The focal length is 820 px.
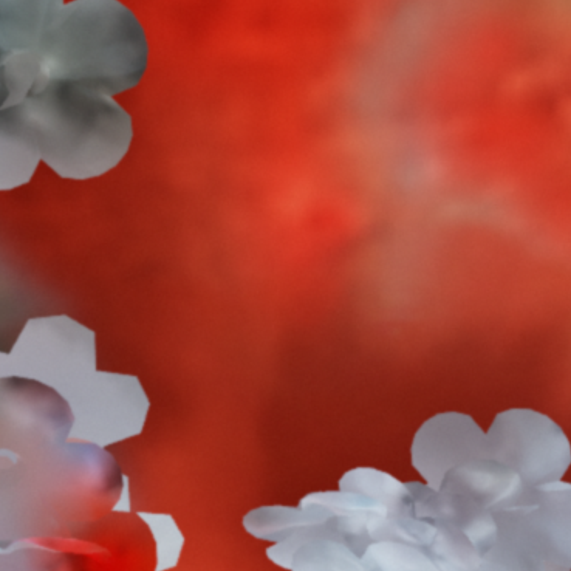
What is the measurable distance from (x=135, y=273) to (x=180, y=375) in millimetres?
13

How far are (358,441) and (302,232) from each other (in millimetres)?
26

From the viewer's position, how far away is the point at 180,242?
85mm

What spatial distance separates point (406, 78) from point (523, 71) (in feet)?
0.038

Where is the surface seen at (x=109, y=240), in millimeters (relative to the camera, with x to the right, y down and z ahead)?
(-18, -5, 85)

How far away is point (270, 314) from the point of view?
0.088 m

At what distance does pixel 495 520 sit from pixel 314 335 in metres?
0.029

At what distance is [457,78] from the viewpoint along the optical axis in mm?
80

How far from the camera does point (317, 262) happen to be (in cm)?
8.7

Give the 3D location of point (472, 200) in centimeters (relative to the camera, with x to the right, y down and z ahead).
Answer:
(1.9, -0.9, 8.5)

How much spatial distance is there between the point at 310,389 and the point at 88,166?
34mm

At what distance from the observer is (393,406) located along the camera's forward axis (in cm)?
9.3

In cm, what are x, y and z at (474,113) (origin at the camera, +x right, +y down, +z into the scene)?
(1.9, -1.7, 8.2)

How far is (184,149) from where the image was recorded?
8.2cm

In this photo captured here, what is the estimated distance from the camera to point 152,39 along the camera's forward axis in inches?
3.08

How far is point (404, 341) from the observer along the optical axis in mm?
90

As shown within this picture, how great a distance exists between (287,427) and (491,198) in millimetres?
34

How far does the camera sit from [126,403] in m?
0.089
